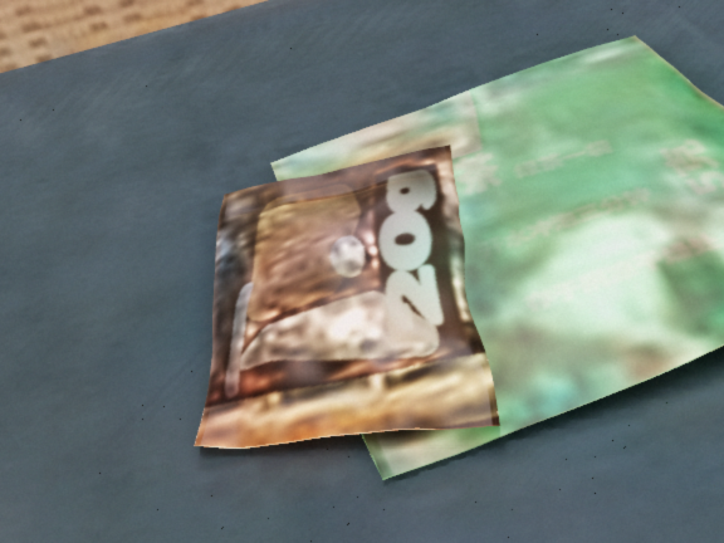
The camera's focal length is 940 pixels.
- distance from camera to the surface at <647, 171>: 18 cm.
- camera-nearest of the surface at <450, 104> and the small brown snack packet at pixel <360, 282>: The small brown snack packet at pixel <360, 282>.
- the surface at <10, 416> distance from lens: 17 cm.
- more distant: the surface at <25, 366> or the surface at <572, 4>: The surface at <572, 4>.
